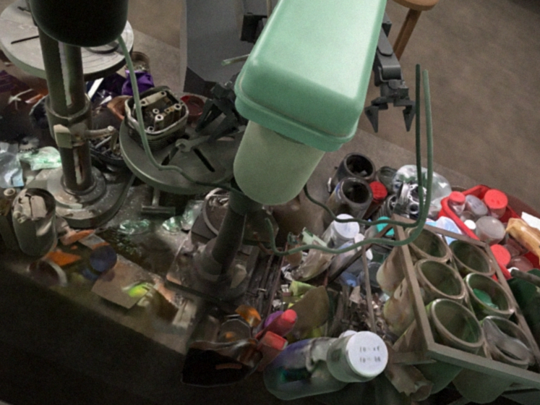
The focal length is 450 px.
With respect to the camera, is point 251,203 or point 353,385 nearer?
point 251,203

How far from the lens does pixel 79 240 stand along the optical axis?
1.362 meters

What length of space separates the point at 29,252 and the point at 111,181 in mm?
318

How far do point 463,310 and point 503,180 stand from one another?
1.311 m

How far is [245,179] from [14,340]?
34.40 inches

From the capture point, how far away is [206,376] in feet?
3.717

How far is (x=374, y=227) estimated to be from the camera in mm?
1458

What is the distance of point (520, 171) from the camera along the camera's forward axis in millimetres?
2120

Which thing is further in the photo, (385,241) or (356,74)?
(385,241)

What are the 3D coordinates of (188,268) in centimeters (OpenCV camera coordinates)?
(-24.9, 20.1, 139.0)

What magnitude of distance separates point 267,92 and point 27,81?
1.416m

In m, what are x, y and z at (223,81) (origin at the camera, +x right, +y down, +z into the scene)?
(-0.159, -0.417, 1.552)

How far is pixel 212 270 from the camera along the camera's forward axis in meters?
1.361

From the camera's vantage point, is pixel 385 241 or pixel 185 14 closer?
pixel 385 241

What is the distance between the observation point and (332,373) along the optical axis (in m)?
1.042

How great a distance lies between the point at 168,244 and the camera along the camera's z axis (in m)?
1.454

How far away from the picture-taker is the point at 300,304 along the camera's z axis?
132.4 centimetres

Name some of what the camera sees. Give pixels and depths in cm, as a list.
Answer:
- cord [270,227]: 92.7 cm
- mint-green drill press cover [311,41]: 61.5 cm
